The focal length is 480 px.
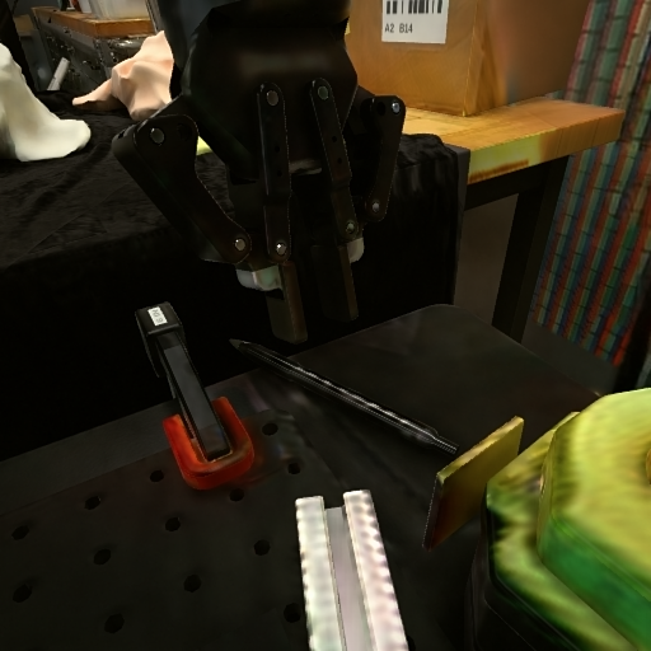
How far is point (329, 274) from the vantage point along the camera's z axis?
9.25 inches

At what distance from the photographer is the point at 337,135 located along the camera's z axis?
204 millimetres

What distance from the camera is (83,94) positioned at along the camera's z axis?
0.732 metres

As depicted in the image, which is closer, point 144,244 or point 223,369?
point 144,244

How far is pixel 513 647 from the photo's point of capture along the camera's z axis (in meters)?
0.119

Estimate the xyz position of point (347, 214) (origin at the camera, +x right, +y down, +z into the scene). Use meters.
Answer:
(0.010, -0.051, 0.220)

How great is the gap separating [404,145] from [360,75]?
29.4cm

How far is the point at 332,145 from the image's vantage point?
0.203 meters

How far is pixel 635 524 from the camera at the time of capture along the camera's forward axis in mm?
105

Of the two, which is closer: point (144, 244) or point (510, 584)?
point (510, 584)

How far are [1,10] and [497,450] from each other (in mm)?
828

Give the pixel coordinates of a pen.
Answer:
(401, 425)

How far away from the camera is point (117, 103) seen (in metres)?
0.688

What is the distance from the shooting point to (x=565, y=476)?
11.6cm

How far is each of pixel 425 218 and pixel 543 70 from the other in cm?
36.4

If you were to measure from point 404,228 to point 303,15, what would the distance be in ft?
1.045

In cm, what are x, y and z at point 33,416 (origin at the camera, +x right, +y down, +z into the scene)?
(-21.5, 6.7, 35.5)

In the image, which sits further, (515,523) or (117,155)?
(117,155)
